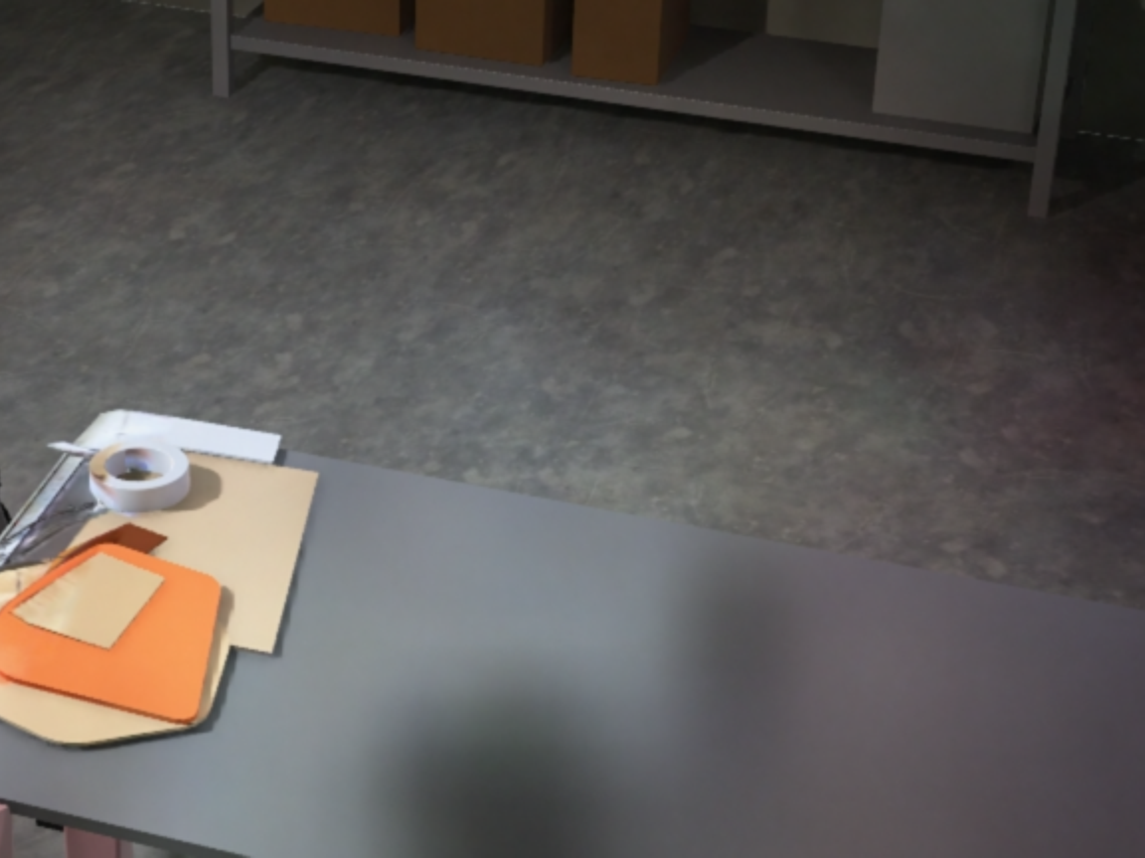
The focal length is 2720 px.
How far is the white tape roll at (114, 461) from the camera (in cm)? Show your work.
Real span ≈ 8.6 cm
Edges: (89, 476), (188, 476)
Span in the image = 188 − 89 = 99 px
Depth = focal length × real span ÷ span in the image = 2720 × 8.6 ÷ 99 = 236.3 cm
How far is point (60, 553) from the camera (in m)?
2.300
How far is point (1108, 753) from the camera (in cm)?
205.9
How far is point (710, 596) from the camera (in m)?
2.250
